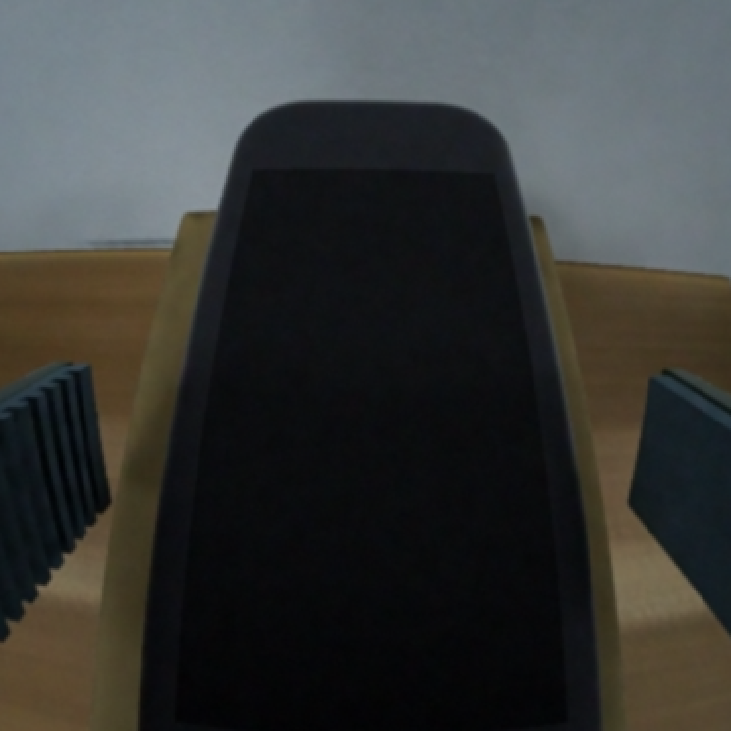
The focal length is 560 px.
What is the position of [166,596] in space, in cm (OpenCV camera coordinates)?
(-2.6, 3.0, 6.6)

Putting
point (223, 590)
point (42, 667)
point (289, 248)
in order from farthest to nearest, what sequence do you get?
point (42, 667) → point (289, 248) → point (223, 590)

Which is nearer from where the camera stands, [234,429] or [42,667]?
[234,429]

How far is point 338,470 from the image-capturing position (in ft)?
0.244

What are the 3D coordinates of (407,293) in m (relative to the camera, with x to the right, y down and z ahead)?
(0.007, -0.011, 0.089)

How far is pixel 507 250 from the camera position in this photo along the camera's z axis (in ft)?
0.310

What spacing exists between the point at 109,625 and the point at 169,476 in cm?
3.5

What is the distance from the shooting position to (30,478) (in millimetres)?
62

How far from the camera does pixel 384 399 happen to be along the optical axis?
0.262 ft

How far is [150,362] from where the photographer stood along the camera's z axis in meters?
0.110

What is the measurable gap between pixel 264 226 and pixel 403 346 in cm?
3.4

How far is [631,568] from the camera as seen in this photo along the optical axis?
22.2cm

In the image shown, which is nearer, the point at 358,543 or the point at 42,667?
the point at 358,543

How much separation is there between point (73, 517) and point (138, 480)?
24 mm

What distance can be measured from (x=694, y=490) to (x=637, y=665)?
7.51 inches

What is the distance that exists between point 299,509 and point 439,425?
0.022 metres

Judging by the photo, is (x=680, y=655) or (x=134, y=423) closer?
(x=134, y=423)

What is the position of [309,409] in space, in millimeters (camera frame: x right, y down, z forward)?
(-8, 6, 79)

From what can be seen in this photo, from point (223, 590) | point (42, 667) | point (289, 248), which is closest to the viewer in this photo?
point (223, 590)

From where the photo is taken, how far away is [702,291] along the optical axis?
302 millimetres

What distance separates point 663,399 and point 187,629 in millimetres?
72

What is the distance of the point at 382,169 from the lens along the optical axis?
10.5 cm

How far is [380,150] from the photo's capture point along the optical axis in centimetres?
10.8
